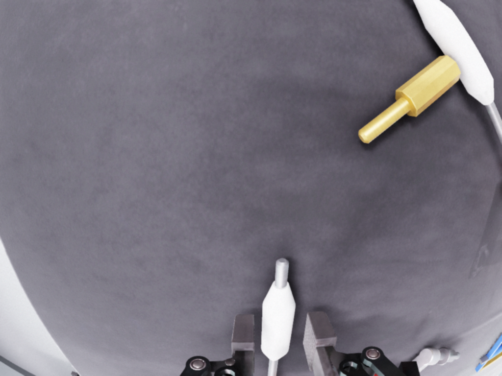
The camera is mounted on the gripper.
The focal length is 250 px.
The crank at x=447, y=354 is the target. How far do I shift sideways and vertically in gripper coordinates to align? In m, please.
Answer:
0.131m right, 0.065m down
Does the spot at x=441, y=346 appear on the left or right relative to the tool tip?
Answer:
right
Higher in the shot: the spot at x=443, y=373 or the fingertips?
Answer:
the fingertips
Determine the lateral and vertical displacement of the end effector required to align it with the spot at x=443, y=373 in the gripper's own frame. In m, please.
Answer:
0.174m right, 0.128m down
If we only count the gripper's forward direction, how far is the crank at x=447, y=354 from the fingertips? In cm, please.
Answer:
1.4cm
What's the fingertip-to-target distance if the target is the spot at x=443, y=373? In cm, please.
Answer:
21.9cm
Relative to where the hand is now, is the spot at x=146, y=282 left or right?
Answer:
left
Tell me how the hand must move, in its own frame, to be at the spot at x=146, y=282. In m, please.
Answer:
0.057m left, 0.017m up, 0.009m forward
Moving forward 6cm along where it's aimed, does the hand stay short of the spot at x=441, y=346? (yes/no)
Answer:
no
